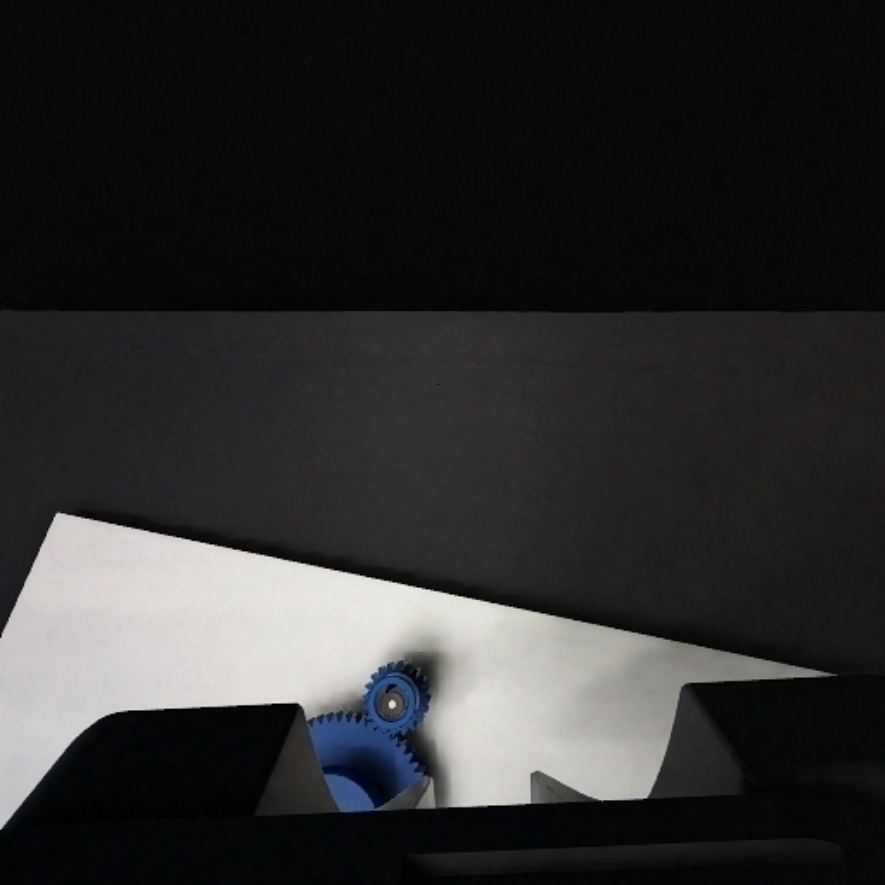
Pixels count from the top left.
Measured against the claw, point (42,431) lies left.
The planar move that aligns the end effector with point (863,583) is 5.8 inches right and 0.8 inches up.
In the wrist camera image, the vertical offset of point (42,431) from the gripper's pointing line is 2.5 inches up.
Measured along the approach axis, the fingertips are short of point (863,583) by 2.7 inches.
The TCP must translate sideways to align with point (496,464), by 0.5 inches right.
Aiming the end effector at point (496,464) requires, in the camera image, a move up.
